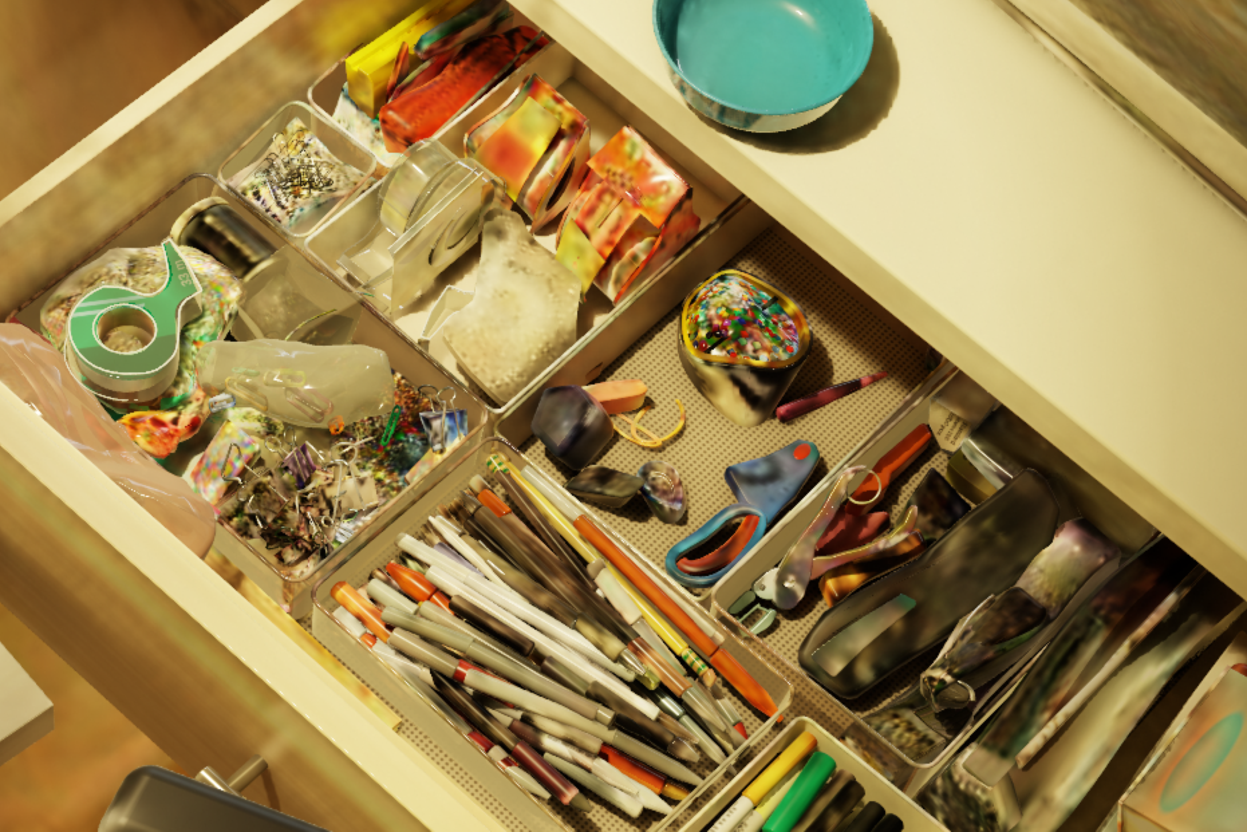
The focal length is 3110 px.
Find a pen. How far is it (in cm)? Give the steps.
Location: (648, 654)
Endpoints: (480, 493), (725, 729)
Apparent size = √((725 - 480)² + (729 - 493)²) = 340 px
Real size ≈ 19.2 cm
Depth = focal length · real size / apparent size = 3110 · 19.2 / 340 = 175.6 cm
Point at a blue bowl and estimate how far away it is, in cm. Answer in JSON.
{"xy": [744, 12], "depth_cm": 167.3}
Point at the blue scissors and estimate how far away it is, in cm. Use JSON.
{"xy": [764, 501], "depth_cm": 172.6}
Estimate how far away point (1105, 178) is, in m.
1.664
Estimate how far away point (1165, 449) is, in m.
1.583
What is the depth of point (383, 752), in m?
1.475
